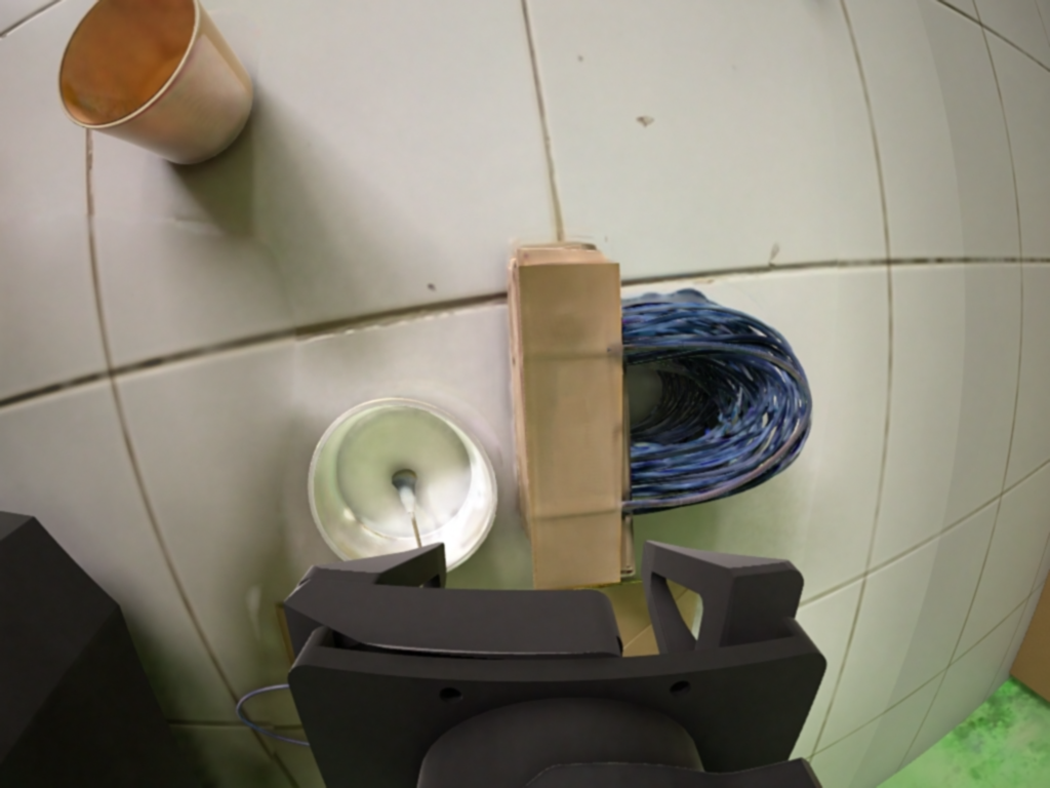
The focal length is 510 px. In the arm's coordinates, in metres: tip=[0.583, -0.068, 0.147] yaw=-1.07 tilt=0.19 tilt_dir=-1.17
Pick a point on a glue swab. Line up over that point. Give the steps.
Glue swab: pixel (405, 483)
Where the gripper would land: (494, 445)
Error right in the picture ≈ -0.056 m
Error up in the picture ≈ -0.016 m
Picture right, in the arm's axes = (cos(yaw), sin(yaw)) = (cos(-1.07), sin(-1.07)) = (0.480, -0.877)
Picture up, in the arm's axes = (-sin(yaw), cos(yaw)) = (0.877, 0.480)
Move = error right × picture right + error up × picture up = -0.056 × (0.480, -0.877) + (-0.016) × (0.877, 0.480) = (-0.041, 0.041) m
New position = tip + move = (0.583, -0.068) + (-0.041, 0.041) = (0.542, -0.027) m
Length of the move = √((-0.041)² + 0.041²) = 0.058 m
Lined up before the move (within 0.02 m)? 0.058 ≥ 0.02, so no
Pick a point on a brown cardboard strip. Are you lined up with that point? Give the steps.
Brown cardboard strip: pixel (572, 366)
Where the gripper would land: (494, 445)
Error right in the picture ≈ 0.025 m
Error up in the picture ≈ 0.062 m
Picture right, in the arm's axes = (cos(yaw), sin(yaw)) = (cos(-1.07), sin(-1.07)) = (0.480, -0.877)
Picture up, in the arm's axes = (-sin(yaw), cos(yaw)) = (0.877, 0.480)
Move = error right × picture right + error up × picture up = 0.025 × (0.480, -0.877) + 0.062 × (0.877, 0.480) = (0.066, 0.008) m
New position = tip + move = (0.583, -0.068) + (0.066, 0.008) = (0.649, -0.060) m
Length of the move = √(0.066² + 0.008²) = 0.066 m
Lined up (within 0.02 m)? 0.066 ≥ 0.02, so no
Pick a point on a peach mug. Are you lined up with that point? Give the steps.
Peach mug: pixel (120, 63)
Where the gripper would land: (494, 445)
Error right in the picture ≈ -0.221 m
Error up in the picture ≈ 0.240 m
Picture right, in the arm's axes = (cos(yaw), sin(yaw)) = (cos(-1.07), sin(-1.07)) = (0.480, -0.877)
Picture up, in the arm's axes = (-sin(yaw), cos(yaw)) = (0.877, 0.480)
Move = error right × picture right + error up × picture up = -0.221 × (0.480, -0.877) + 0.240 × (0.877, 0.480) = (0.104, 0.309) m
New position = tip + move = (0.583, -0.068) + (0.104, 0.309) = (0.687, 0.241) m
Length of the move = √(0.104² + 0.309²) = 0.326 m
Lined up (within 0.02 m)? 0.326 ≥ 0.02, so no
